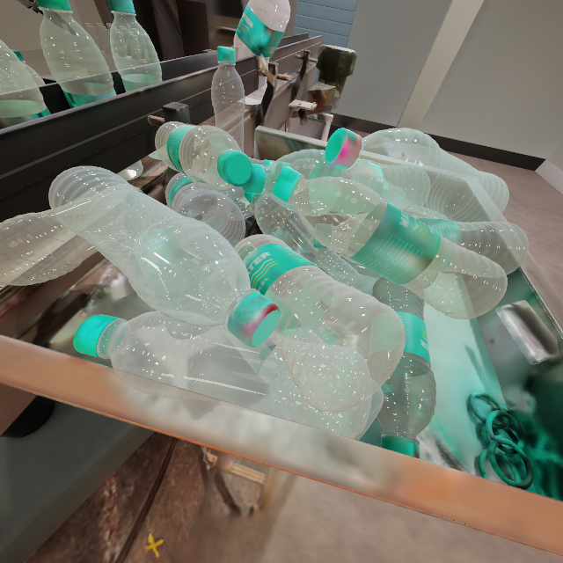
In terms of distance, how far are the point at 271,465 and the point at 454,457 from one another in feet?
0.70

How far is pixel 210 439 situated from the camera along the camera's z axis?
0.14m

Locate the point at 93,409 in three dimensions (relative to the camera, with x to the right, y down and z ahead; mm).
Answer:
(-119, 81, 143)

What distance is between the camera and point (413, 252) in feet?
0.67

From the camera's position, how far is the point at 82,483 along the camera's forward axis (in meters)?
0.69

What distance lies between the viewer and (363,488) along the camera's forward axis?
0.14m

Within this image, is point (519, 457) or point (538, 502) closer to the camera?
point (538, 502)

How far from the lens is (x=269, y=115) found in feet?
2.94

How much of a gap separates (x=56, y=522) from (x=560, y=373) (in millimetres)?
1261

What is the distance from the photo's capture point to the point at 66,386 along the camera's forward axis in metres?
0.15

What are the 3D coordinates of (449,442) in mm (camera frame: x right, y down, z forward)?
(177, 169, 237)

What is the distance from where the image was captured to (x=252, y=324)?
0.12 meters

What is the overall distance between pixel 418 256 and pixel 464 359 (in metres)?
0.20

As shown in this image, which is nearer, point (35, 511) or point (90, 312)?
point (90, 312)

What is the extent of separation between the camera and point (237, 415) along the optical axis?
0.15 metres

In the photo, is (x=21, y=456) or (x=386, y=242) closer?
(x=386, y=242)

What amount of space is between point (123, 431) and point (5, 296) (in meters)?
0.72
